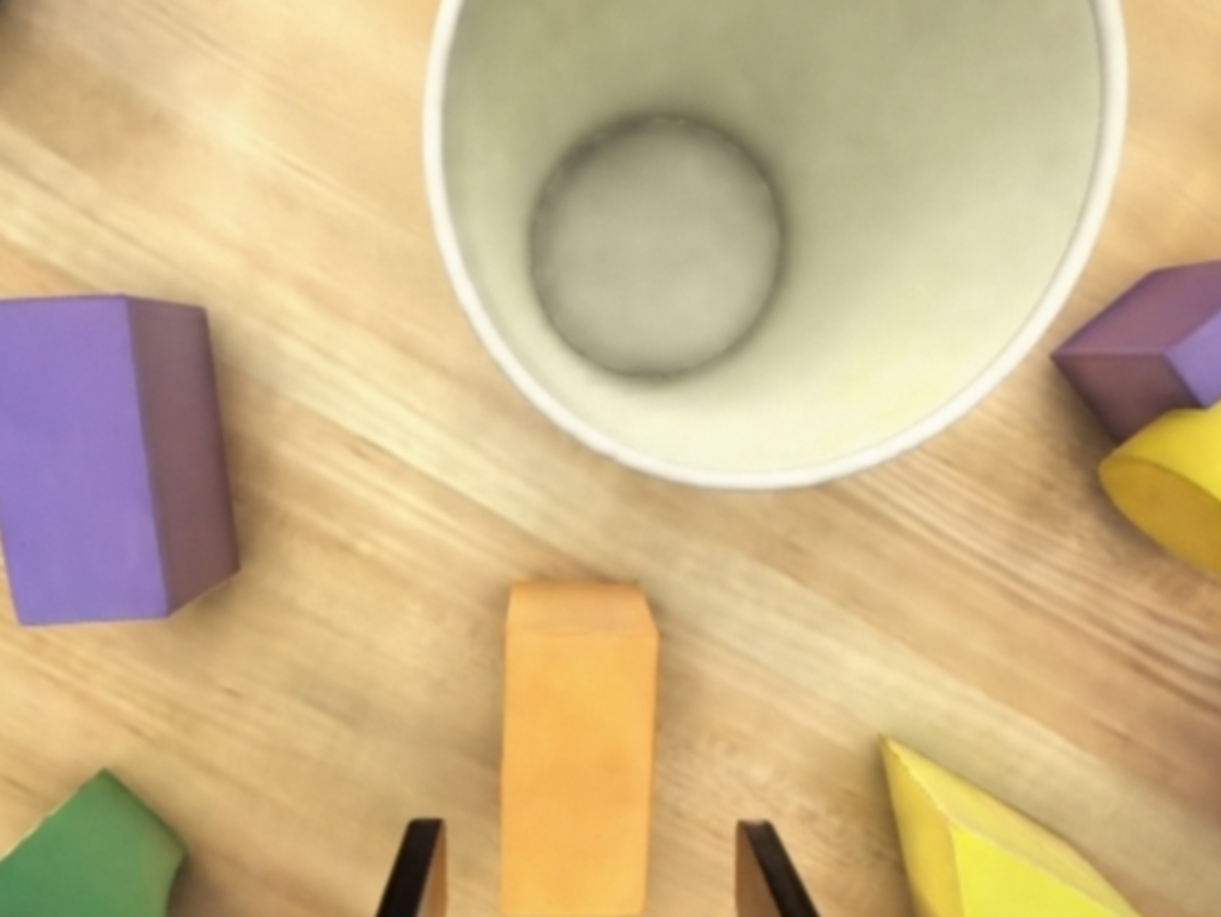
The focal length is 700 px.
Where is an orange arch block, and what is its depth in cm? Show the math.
Location: (589, 749)
Opposite edges: (503, 747), (654, 753)
Size in the image = √((654 - 503)² + (753 - 747)²) = 151 px
Real size ≈ 3.7 cm
Distance = focal length × real size / size in the image = 700 × 3.7 / 151 = 17.2 cm
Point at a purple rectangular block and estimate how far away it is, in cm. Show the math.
Location: (66, 368)
Opposite edges: (83, 295), (126, 619)
Size in the image = √((126 - 83)² + (619 - 295)²) = 327 px
Real size ≈ 7.5 cm
Distance = focal length × real size / size in the image = 700 × 7.5 / 327 = 16.1 cm
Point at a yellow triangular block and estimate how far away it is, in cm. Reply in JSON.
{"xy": [957, 848], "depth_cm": 17.7}
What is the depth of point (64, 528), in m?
0.161
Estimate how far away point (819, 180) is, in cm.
13.6
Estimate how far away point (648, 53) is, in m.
0.125
